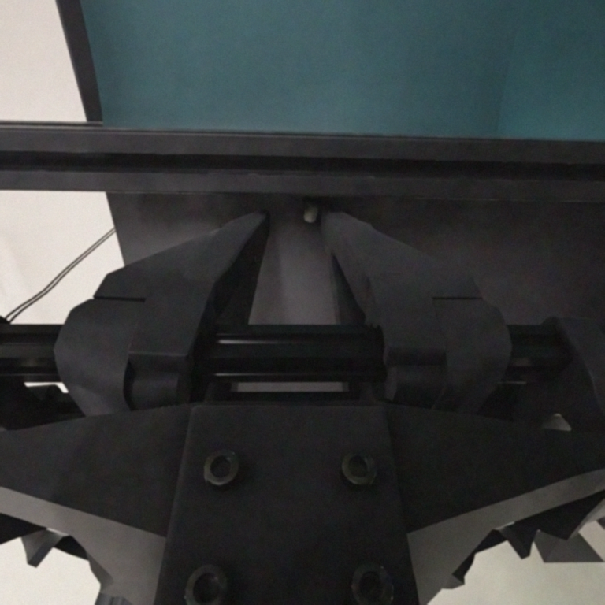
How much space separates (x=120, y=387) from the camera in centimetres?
7.3

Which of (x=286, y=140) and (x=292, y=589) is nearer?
(x=292, y=589)

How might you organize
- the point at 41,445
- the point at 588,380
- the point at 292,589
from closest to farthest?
1. the point at 292,589
2. the point at 41,445
3. the point at 588,380

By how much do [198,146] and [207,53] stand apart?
1.18 inches

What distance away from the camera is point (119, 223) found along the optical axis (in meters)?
0.163

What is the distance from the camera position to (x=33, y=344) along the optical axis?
8.9 cm

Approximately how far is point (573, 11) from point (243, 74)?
0.346ft

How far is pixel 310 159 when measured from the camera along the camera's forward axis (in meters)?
0.135

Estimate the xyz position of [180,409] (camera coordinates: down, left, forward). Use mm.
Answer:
(17, 19, 61)

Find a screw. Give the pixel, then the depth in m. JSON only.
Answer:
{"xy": [313, 204], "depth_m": 0.151}

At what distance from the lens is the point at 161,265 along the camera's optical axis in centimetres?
9.4

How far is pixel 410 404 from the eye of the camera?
84 mm

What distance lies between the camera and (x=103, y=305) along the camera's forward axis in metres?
0.081

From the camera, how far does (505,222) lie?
0.540 feet

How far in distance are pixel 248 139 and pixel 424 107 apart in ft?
0.202

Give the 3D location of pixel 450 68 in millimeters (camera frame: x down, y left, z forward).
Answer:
(-77, -49, 129)

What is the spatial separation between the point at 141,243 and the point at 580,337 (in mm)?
158

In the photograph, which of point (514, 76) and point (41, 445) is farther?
point (514, 76)
